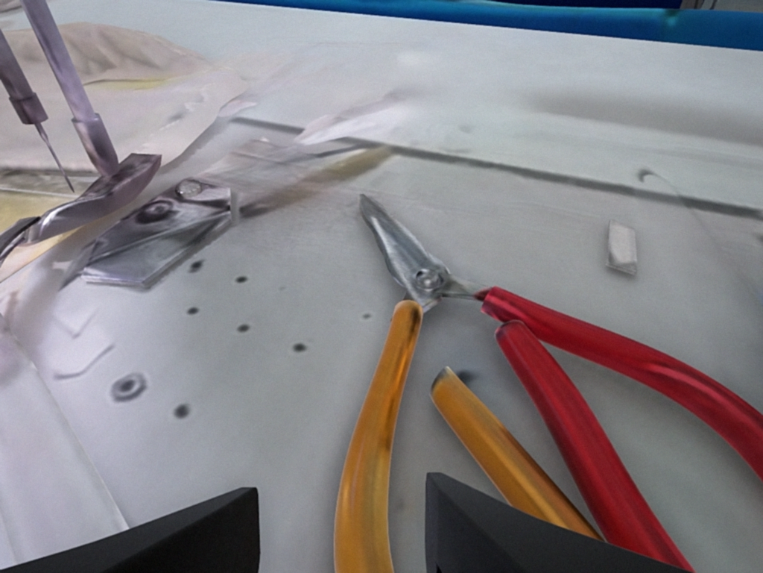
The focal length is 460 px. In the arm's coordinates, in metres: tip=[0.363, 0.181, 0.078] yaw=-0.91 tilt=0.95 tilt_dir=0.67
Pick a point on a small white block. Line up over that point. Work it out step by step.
Small white block: at (621, 242)
Where the gripper would land: (345, 540)
Offset right in the picture ≈ 0.091 m
Offset up in the picture ≈ 0.099 m
Picture right, in the arm's axes = (cos(yaw), sin(yaw)) = (cos(-0.91), sin(-0.91)) = (0.614, -0.790)
Picture up, in the arm's axes = (-sin(yaw), cos(yaw)) = (0.790, 0.614)
Move = offset right · picture right + offset up · picture up = 0.091 · (0.614, -0.790) + 0.099 · (0.790, 0.614) = (0.134, -0.011) m
Goal = tip + move = (0.363, 0.181) + (0.134, -0.011) = (0.497, 0.170) m
Length of the move = √(0.134² + (-0.011)²) = 0.134 m
Lined up to begin with (within 0.02 m)? 0.134 ≥ 0.02, so no
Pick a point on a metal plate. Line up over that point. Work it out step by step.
Metal plate: at (179, 205)
Where the gripper would land: (345, 540)
Offset right in the picture ≈ -0.073 m
Offset up in the picture ≈ 0.125 m
Picture right, in the arm's axes = (cos(yaw), sin(yaw)) = (cos(-0.91), sin(-0.91)) = (0.614, -0.790)
Picture up, in the arm's axes = (-sin(yaw), cos(yaw)) = (0.790, 0.614)
Move = offset right · picture right + offset up · picture up = -0.073 · (0.614, -0.790) + 0.125 · (0.790, 0.614) = (0.054, 0.134) m
Goal = tip + move = (0.363, 0.181) + (0.054, 0.134) = (0.417, 0.315) m
Length of the move = √(0.054² + 0.134²) = 0.144 m
Lined up to begin with (within 0.02 m)? 0.144 ≥ 0.02, so no
